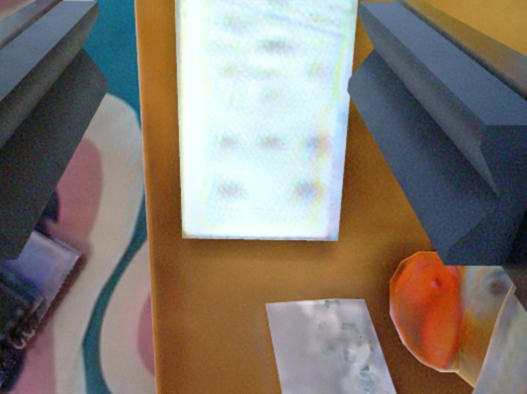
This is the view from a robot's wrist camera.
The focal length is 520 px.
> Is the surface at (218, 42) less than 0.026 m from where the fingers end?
yes
